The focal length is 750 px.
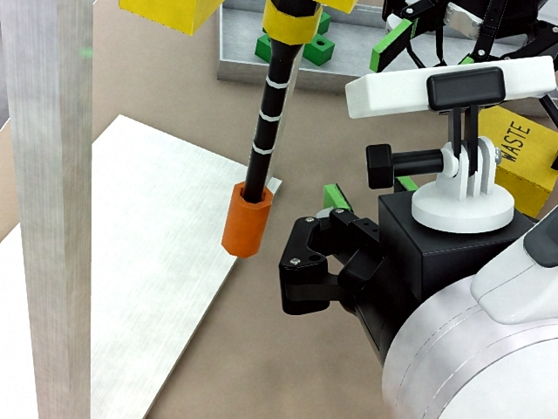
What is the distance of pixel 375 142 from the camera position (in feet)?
2.555

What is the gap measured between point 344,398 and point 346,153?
10.93 inches

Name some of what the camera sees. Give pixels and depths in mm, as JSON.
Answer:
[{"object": "guard", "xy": [241, 229], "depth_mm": 488}]

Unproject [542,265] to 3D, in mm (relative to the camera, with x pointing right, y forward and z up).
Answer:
(89, 255, -19)

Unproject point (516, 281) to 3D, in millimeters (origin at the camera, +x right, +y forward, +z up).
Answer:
(81, 257, -25)

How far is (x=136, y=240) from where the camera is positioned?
2.039 feet

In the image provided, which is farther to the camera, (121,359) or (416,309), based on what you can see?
(121,359)

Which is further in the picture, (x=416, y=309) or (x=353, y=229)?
(x=353, y=229)

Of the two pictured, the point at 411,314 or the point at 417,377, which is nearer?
the point at 417,377

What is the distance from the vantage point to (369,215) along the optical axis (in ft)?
2.310

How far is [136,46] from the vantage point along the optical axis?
2.677 feet

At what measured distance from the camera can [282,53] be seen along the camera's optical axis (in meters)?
0.395

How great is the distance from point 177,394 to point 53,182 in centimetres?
30.9

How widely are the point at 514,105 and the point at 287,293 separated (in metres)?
0.572

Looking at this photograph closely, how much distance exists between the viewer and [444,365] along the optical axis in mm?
250

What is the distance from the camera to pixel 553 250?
256 millimetres

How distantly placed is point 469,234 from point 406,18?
30.4cm

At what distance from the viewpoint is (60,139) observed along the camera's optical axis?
25.2 cm
